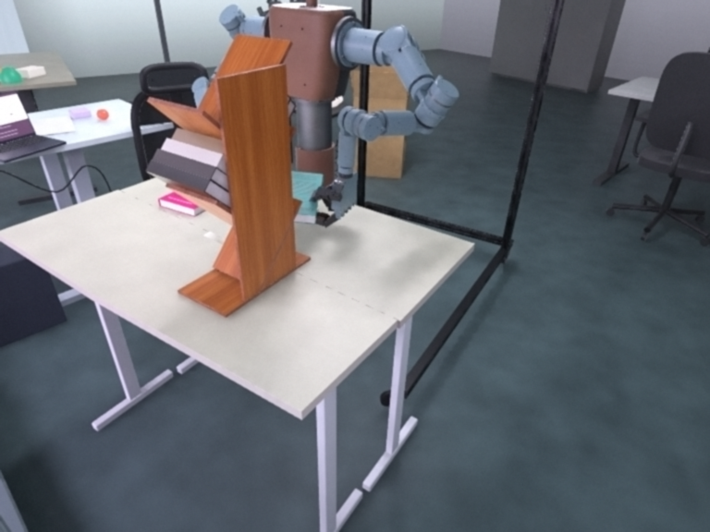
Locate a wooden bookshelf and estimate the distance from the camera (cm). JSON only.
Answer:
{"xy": [252, 63], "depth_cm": 100.9}

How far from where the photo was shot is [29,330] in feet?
7.194

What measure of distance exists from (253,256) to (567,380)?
5.143 feet

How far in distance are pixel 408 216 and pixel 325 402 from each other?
205.0cm

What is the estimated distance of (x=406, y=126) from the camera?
129.6 centimetres

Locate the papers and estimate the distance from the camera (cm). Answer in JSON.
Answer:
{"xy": [55, 128], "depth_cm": 222.2}

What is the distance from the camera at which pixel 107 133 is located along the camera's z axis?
2202mm

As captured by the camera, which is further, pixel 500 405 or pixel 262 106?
pixel 500 405

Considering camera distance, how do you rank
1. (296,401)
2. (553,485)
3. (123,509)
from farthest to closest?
1. (553,485)
2. (123,509)
3. (296,401)

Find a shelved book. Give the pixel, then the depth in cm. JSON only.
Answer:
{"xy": [161, 172], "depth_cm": 98.3}

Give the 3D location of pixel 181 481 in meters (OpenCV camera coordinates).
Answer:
(-0.581, 0.724, 1.615)

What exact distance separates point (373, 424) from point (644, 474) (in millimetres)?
960

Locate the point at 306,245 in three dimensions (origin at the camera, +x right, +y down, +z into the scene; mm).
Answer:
(-137, -59, 1360)

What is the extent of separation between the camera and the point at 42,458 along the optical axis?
5.501ft

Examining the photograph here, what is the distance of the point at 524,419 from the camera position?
1.865m

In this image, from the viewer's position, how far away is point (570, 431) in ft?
5.977

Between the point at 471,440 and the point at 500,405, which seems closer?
the point at 471,440

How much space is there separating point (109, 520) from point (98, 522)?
0.105 ft

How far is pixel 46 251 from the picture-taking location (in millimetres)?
1301

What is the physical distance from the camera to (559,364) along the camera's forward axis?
2128 millimetres
